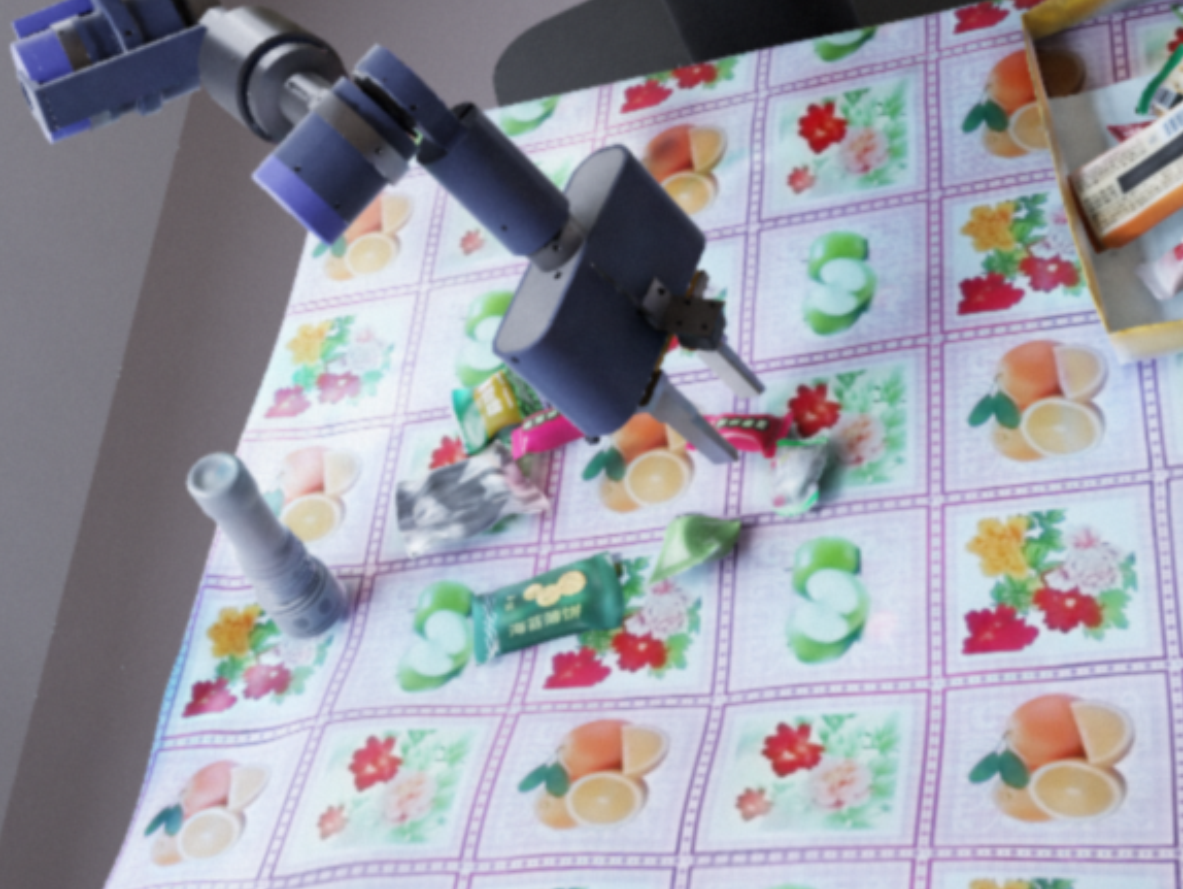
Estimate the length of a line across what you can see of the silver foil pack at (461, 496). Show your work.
True size ≈ 8.8 cm
Opposite edges: (397, 521), (522, 474)
Size in pixels = √((522 − 397)² + (521 − 474)²) = 134 px
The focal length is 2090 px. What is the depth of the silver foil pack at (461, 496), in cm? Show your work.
Distance = focal length × true size ÷ size in pixels = 2090 × 8.8 ÷ 134 = 137.3 cm
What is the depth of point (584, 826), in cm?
114.5
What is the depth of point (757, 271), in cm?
141.8
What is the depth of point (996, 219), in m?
1.358
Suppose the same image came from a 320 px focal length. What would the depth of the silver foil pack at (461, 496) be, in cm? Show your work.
Distance = focal length × true size ÷ size in pixels = 320 × 8.8 ÷ 134 = 21.0 cm
